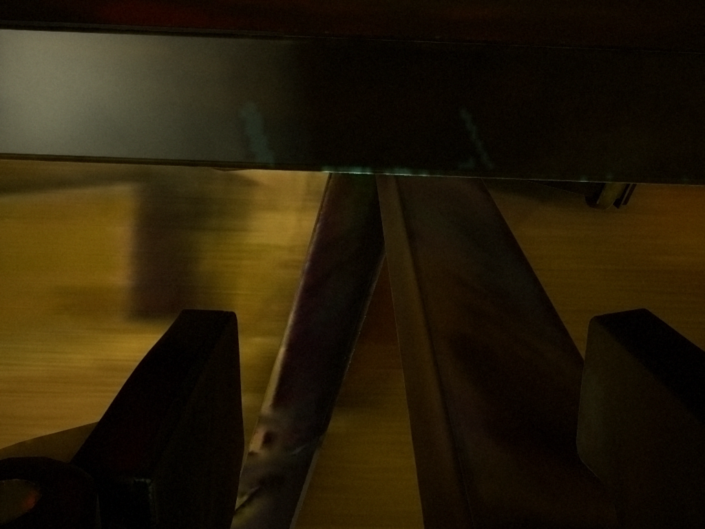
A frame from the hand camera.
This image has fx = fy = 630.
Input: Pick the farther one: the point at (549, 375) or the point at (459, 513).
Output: The point at (549, 375)
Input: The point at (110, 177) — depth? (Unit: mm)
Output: 922 mm
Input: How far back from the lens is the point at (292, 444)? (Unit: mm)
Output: 1113 mm
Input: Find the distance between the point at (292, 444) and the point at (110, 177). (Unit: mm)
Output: 542 mm
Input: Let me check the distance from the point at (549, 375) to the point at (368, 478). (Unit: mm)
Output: 943 mm
